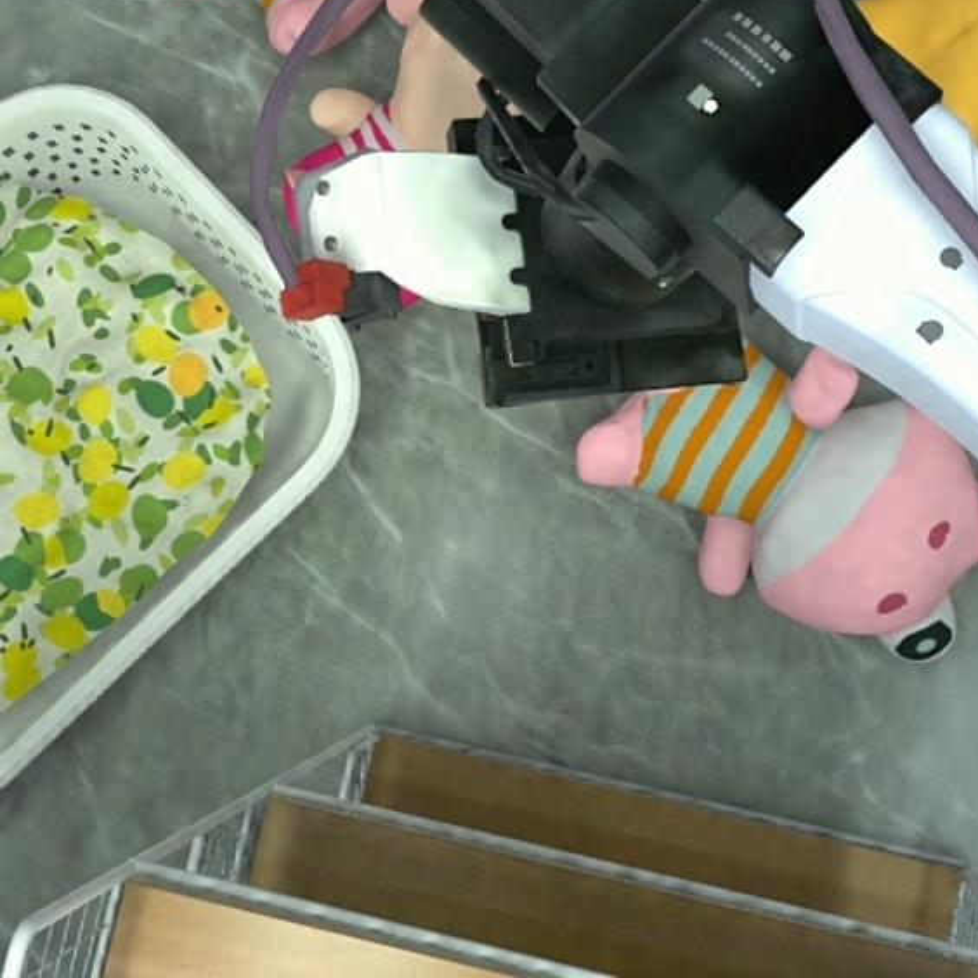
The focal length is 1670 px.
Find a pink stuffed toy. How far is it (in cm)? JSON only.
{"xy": [848, 545], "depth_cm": 74.8}
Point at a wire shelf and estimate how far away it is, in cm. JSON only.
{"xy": [318, 911], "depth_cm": 42.7}
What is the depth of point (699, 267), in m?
0.466
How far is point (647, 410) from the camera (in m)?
0.790
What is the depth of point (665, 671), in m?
0.833
